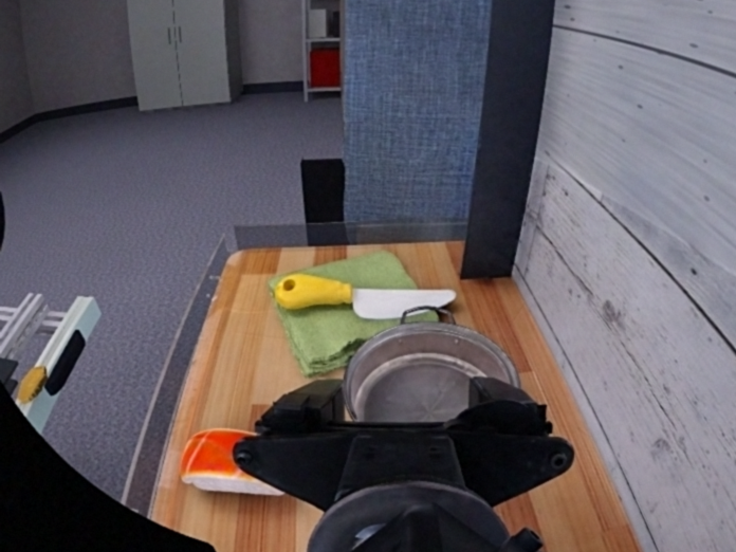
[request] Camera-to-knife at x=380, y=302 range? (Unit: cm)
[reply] 29.7
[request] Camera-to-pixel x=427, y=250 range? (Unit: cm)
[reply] 38.2
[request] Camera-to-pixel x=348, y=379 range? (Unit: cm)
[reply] 21.7
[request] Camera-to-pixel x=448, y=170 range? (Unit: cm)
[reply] 38.3
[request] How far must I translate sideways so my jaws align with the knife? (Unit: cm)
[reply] 1.8 to the left
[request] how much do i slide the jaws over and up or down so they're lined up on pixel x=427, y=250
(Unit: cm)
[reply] 2.1 to the right, 7.6 up
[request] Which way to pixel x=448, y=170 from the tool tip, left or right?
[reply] right
